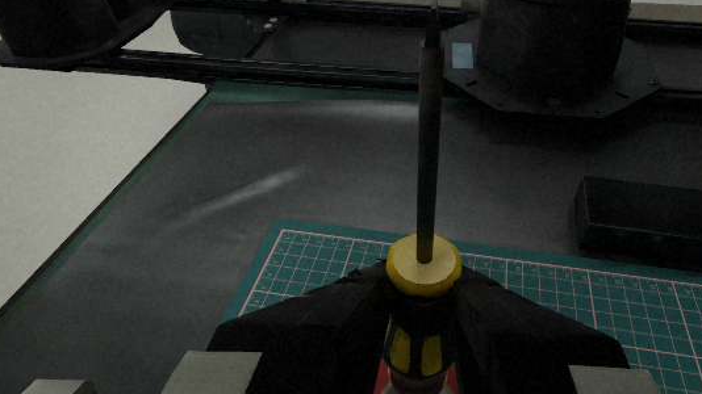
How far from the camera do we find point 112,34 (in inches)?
19.34

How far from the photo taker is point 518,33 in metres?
0.366

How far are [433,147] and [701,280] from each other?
0.256 metres

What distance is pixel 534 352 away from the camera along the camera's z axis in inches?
3.22

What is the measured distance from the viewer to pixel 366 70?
443 mm

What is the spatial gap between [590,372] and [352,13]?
1.854 ft

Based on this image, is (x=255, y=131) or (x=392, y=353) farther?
(x=255, y=131)

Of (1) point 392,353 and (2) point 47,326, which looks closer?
(1) point 392,353

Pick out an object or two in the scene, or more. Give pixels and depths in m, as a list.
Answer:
- long black bar (622, 210): 0.276 m

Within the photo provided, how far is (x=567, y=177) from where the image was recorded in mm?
339

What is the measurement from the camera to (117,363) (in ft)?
0.861

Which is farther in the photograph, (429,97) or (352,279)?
(352,279)

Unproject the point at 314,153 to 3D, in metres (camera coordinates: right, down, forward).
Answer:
(-0.028, -0.036, 0.385)

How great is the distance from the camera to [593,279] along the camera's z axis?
267 millimetres

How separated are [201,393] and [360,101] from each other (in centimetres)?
38.1

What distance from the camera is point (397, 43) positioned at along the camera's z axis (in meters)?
0.533

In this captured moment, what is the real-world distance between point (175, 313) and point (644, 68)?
1.428ft

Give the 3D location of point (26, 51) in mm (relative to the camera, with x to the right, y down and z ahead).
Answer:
(-297, -135, 465)
